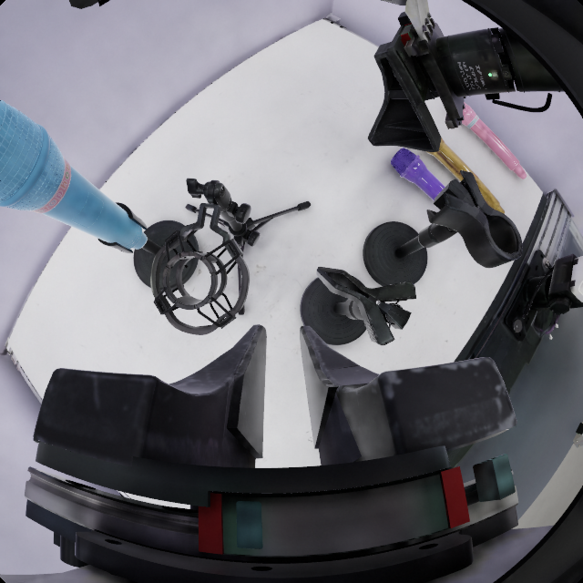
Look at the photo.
Q1. How far does the camera sit from the pink microphone @ (479, 126)? Use a full sentence.
A1. The pink microphone @ (479, 126) is at a depth of 42.3 centimetres.

Q2. Which is closest to the camera between the purple microphone @ (416, 169) and the light blue microphone @ (25, 164)? Use a full sentence.
A2. Measured from the camera, the closer of the purple microphone @ (416, 169) and the light blue microphone @ (25, 164) is the light blue microphone.

Q3. The black microphone stand @ (240, 216): less than 50 centimetres from camera? Write 1 for yes and 0 for no.
A3. 1

Q4. Estimate how far from the lens the spot at pixel (541, 311) is. Use a full sentence.
A4. The camera is separated from the spot at pixel (541, 311) by 44.3 centimetres.

